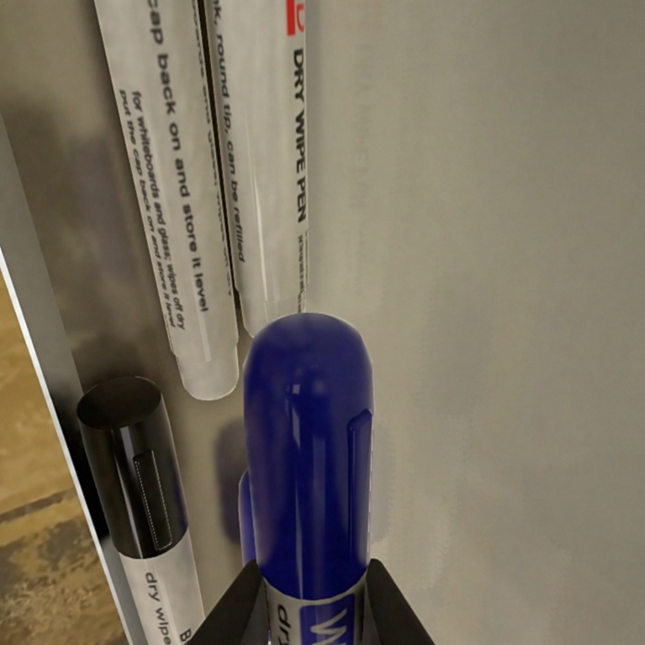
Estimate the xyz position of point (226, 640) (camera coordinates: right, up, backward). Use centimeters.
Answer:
(-1.2, -4.1, -7.3)

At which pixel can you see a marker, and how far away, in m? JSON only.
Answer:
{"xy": [255, 135], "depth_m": 0.102}

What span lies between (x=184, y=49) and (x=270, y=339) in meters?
0.051

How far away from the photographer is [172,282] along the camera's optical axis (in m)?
0.109

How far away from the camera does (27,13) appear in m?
0.090

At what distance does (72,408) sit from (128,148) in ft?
0.185

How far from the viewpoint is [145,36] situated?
85 mm

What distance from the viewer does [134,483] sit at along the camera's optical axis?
12.1 cm

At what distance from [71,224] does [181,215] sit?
0.024 meters

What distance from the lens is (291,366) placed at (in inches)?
2.63

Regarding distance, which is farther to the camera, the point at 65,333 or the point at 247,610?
the point at 65,333

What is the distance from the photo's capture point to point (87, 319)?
0.118m

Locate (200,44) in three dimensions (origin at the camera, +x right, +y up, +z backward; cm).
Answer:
(-2.0, 4.6, -9.3)

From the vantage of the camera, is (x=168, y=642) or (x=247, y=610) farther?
(x=168, y=642)

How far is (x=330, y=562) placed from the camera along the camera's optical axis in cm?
8.1

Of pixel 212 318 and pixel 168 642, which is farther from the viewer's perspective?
pixel 168 642

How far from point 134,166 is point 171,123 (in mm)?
12

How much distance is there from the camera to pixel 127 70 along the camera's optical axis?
88 millimetres
